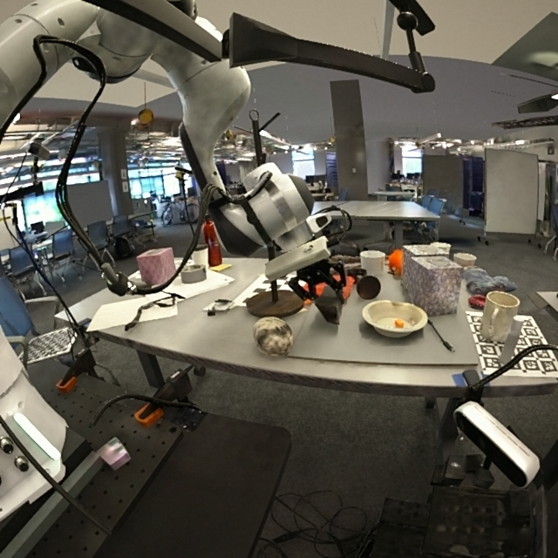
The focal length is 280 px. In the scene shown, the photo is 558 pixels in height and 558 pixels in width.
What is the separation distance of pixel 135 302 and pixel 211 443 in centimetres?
74.5

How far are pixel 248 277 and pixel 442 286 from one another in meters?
0.692

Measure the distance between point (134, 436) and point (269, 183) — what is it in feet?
1.443

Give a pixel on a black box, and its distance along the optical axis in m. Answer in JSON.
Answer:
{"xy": [332, 307], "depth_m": 0.615}

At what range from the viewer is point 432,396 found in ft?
1.460

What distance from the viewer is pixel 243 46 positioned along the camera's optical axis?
0.181 meters

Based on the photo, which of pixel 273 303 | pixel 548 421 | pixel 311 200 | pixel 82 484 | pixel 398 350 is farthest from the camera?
pixel 548 421

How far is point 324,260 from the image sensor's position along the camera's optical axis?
23.99 inches

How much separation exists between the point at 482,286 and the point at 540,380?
40.8 cm

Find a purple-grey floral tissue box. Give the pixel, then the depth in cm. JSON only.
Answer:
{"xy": [432, 288], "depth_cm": 63.0}

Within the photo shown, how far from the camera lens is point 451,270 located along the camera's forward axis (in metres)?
0.615

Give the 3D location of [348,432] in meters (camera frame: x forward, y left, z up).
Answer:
(1.172, -0.324, -0.715)

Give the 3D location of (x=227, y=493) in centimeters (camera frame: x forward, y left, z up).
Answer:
(24.3, 5.6, -23.2)

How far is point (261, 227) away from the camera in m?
0.458

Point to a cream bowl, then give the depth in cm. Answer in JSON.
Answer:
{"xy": [414, 320], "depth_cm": 62.7}

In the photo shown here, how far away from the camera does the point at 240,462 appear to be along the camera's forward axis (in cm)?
28.5

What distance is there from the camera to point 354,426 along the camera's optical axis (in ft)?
3.928

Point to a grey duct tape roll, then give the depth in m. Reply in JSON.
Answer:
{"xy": [187, 274], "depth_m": 1.029}

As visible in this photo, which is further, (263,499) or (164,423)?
(164,423)

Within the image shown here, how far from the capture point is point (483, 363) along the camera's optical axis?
0.459 meters

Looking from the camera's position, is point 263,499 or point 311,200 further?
point 311,200
